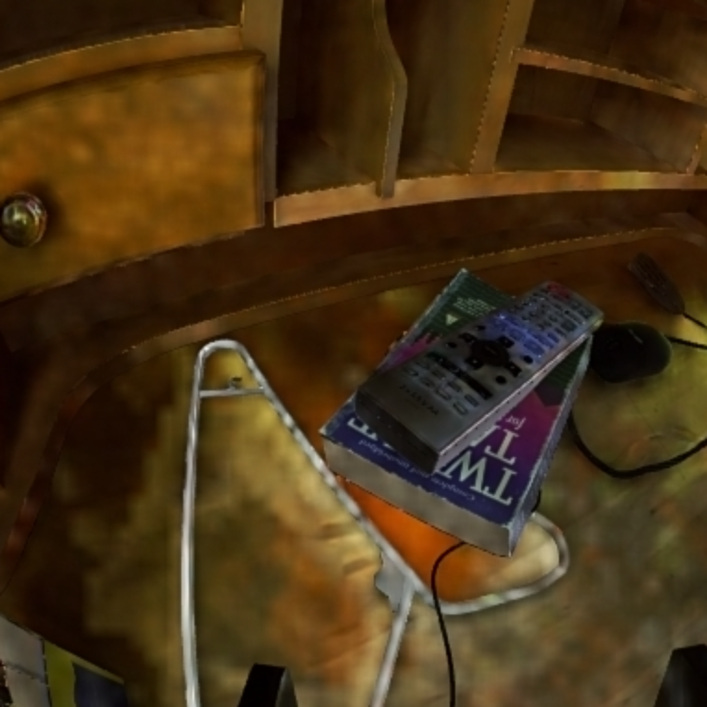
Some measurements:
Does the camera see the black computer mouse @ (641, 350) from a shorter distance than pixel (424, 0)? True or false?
false
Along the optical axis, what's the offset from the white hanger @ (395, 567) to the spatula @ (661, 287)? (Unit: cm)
22.6 cm
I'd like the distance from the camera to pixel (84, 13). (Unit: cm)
22.6 cm
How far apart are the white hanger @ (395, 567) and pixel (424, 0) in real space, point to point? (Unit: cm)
35.8 cm
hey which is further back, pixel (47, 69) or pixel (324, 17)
pixel (324, 17)
